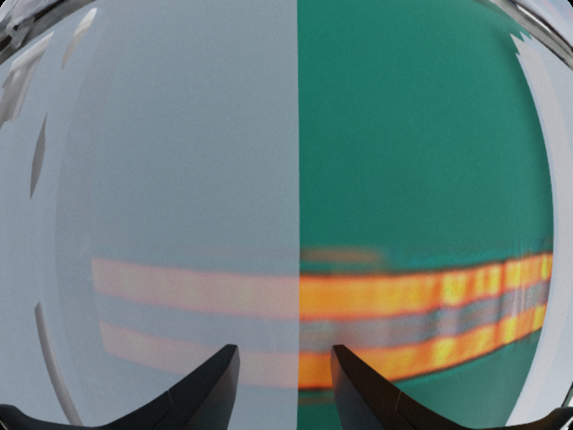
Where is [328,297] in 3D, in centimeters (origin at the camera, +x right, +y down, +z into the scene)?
(1.7, 3.3, 9.3)

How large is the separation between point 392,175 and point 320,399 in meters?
0.106

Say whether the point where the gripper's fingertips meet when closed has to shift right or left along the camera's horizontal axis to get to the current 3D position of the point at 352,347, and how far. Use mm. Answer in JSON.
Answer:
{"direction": "right", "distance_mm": 29}

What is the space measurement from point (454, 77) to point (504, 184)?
66mm

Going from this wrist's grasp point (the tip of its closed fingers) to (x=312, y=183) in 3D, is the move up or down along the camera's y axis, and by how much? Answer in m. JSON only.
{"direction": "up", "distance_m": 0.066}

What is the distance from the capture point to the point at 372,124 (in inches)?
3.83

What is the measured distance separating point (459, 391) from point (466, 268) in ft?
0.251

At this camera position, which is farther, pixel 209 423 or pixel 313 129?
pixel 313 129

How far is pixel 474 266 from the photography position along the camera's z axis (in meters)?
0.093

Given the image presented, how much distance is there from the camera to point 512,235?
0.094 m

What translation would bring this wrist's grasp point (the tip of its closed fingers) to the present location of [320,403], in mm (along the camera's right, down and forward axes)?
(16, 35, 9)

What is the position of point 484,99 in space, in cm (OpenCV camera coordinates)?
(11.7, -6.8, 9.9)

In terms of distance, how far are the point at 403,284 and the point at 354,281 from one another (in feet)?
0.075

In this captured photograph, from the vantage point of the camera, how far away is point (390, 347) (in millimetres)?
91

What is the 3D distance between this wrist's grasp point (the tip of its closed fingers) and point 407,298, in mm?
57

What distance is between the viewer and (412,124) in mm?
97

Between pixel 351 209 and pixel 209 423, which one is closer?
pixel 209 423

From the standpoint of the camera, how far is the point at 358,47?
100 millimetres

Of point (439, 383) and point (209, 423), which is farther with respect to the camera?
point (439, 383)

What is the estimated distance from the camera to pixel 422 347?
9.1 centimetres

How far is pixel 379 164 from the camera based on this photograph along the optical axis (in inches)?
3.79

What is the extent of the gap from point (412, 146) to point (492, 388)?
0.535 feet

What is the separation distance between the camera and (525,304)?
0.300 feet

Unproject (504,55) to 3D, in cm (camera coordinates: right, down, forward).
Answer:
(16.6, -12.1, 10.2)

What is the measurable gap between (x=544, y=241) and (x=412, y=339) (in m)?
0.118
